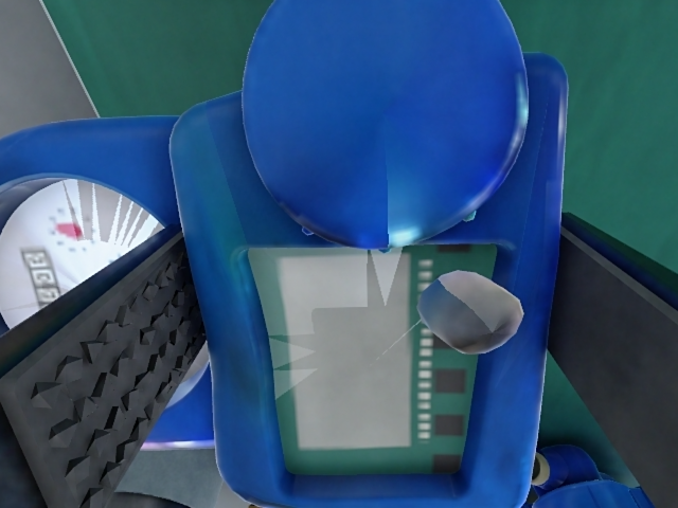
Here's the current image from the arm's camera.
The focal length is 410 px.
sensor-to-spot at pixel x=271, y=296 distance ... 0.085 m.
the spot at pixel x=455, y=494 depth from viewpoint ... 0.091 m.
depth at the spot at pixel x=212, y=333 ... 0.081 m.
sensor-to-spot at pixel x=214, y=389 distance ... 0.087 m.
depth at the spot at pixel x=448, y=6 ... 0.052 m.
